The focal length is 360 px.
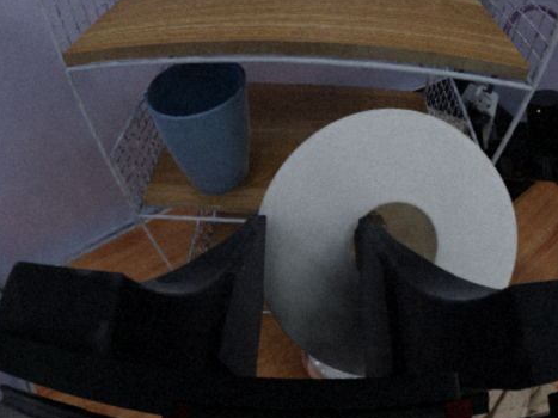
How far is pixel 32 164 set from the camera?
18.10 inches

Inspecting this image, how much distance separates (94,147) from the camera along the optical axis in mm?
508

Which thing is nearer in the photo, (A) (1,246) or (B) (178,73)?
(B) (178,73)

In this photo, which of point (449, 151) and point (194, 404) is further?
point (449, 151)

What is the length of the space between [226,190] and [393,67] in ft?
0.617

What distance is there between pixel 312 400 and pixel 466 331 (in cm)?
3.0

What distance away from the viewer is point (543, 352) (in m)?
0.030

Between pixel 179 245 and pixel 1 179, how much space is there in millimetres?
316

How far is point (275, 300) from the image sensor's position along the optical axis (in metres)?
0.139

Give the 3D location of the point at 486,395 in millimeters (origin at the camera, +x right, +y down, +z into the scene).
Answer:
(49, 46, 69)

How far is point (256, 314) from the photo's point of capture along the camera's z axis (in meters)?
0.122

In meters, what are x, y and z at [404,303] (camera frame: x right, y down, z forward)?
(0.029, 0.023, 0.080)

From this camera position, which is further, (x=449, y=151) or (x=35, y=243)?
(x=35, y=243)

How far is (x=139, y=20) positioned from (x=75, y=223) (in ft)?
1.612

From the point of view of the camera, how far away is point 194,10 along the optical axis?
0.686 feet

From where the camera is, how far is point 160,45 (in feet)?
0.606

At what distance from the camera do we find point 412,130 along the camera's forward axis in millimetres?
136
